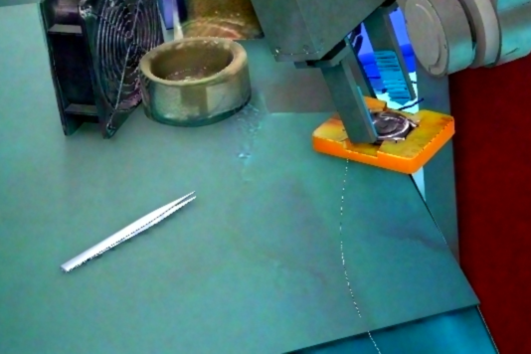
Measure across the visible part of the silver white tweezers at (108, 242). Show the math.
True size ≈ 10.5 cm
Edge pixels: (61, 269), (179, 203)
Apparent size = sqrt((179 - 61)^2 + (269 - 203)^2) = 135 px
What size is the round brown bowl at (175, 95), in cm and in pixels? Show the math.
True size ≈ 9.2 cm
Edge pixels: (141, 88), (249, 75)
Apparent size = sqrt((249 - 141)^2 + (88 - 75)^2) = 109 px
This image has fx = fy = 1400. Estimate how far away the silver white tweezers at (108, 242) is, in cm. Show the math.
Distance = focal length * true size / apparent size = 1400 * 10.5 / 135 = 108.9 cm
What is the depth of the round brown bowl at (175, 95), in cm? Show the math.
Distance = focal length * true size / apparent size = 1400 * 9.2 / 109 = 118.2 cm
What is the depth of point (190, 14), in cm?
130.3
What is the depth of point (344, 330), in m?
0.938
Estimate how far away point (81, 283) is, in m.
0.998
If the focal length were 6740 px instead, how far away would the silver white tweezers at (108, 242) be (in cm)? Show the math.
Distance = focal length * true size / apparent size = 6740 * 10.5 / 135 = 524.2 cm
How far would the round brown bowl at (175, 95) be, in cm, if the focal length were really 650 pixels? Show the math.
Distance = focal length * true size / apparent size = 650 * 9.2 / 109 = 54.9 cm
